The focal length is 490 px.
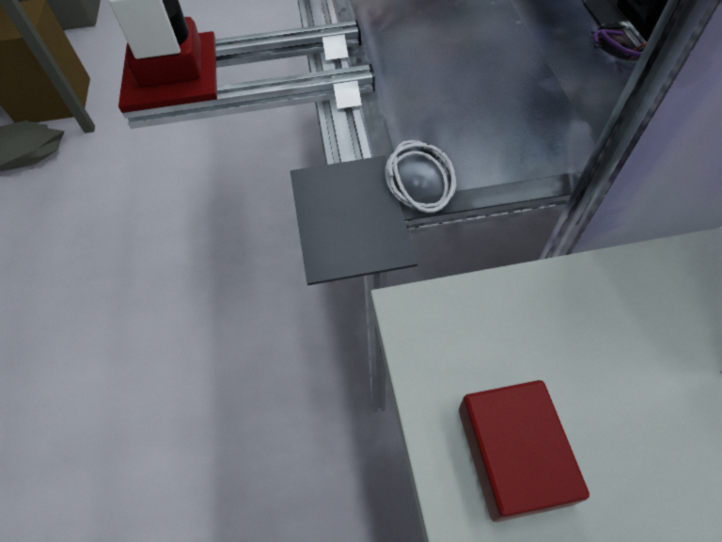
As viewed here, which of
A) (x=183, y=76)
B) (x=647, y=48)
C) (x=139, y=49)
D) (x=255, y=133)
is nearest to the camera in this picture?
(x=647, y=48)

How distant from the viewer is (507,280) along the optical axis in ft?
1.780

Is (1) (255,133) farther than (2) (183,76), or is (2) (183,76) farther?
(1) (255,133)

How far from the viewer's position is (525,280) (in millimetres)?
542

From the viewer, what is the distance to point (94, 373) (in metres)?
1.314

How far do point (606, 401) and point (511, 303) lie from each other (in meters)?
0.129

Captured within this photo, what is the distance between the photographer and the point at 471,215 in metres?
0.624

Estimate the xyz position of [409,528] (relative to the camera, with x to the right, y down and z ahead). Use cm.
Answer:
(10.7, 56.8, 109.0)

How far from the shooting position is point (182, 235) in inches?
61.19

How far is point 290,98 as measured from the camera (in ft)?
2.353

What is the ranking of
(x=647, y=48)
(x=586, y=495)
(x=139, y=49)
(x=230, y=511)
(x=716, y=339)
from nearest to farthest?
(x=586, y=495) < (x=647, y=48) < (x=716, y=339) < (x=139, y=49) < (x=230, y=511)

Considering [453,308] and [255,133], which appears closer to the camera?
[453,308]

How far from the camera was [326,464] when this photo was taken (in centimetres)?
116.9

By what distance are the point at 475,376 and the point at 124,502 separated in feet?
3.353

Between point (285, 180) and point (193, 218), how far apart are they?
326 mm

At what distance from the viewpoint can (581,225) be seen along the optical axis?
0.577 meters

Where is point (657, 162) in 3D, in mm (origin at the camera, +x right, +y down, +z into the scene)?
(299, -109, 497)

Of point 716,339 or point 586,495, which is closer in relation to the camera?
point 586,495

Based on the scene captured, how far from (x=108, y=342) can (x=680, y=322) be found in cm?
134.2

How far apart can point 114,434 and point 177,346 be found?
258 mm

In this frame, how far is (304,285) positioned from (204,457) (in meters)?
0.523

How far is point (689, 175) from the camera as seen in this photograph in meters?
0.528

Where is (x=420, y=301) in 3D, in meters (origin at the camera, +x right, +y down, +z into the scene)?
(0.064, 0.033, 0.532)
